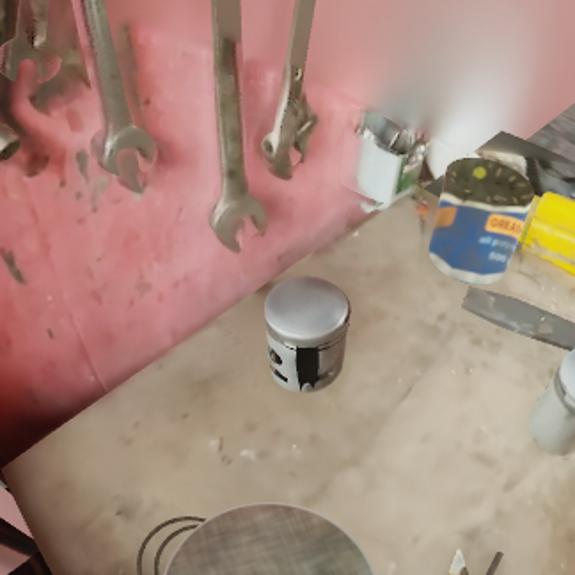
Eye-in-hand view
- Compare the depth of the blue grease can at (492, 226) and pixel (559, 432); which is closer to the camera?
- The nearer one is pixel (559, 432).
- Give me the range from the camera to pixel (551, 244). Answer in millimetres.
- 410 millimetres.
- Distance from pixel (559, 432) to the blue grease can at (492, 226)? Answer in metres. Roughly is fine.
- I get 0.18 metres.
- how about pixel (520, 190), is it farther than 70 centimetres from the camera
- No.
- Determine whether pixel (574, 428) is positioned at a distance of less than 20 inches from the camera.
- Yes.
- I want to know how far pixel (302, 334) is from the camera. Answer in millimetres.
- About 292 millimetres from the camera.
